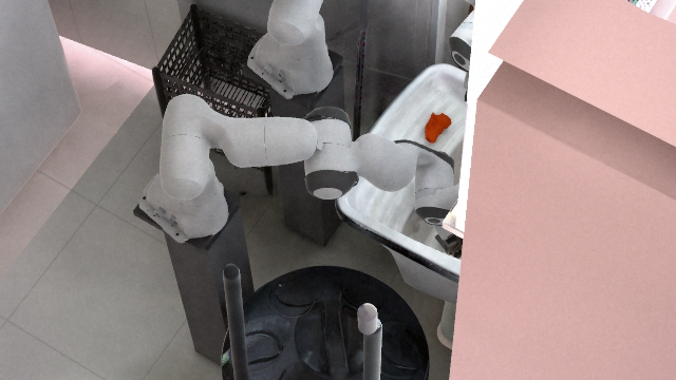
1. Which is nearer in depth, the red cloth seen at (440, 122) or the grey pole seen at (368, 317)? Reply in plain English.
Looks like the grey pole.
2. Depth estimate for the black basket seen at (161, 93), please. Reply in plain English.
That's 4.7 m.
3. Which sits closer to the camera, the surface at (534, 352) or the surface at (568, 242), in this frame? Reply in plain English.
Looks like the surface at (568, 242).
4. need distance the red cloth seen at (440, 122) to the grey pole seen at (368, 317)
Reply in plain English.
Just about 1.3 m.
